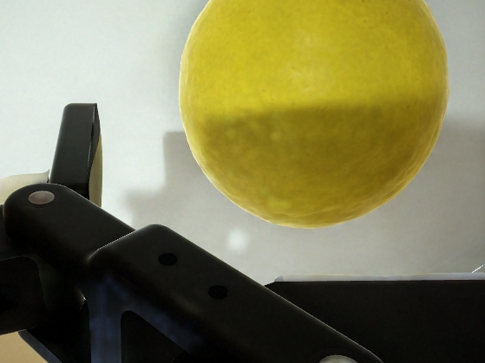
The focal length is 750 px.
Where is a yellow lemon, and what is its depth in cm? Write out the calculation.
Position in the image: (318, 100)
Edges: (179, 108), (446, 108)
Size in pixels = 446 - 179 = 267 px
True size: about 6.4 cm
Depth = focal length * true size / size in pixels = 750 * 6.4 / 267 = 18.0 cm
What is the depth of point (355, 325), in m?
0.095
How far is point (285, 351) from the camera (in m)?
0.082
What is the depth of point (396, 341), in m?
0.093
